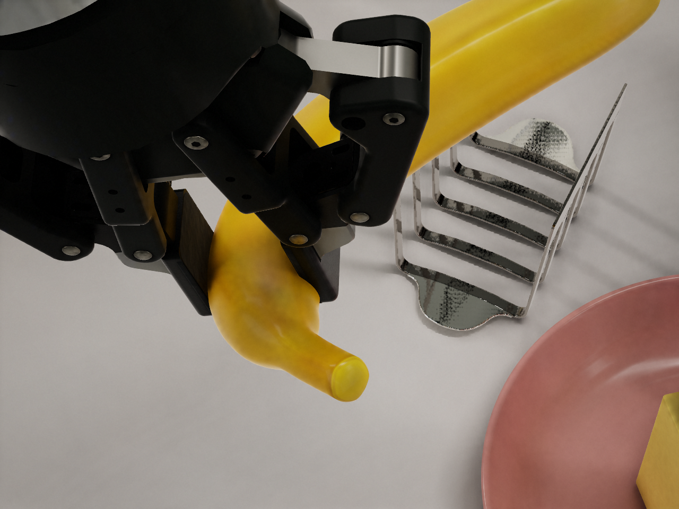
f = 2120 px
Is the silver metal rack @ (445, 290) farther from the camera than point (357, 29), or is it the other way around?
The silver metal rack @ (445, 290)

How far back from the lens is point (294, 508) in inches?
31.0 inches

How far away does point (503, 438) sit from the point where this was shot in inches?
30.9 inches

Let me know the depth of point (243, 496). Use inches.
31.1 inches

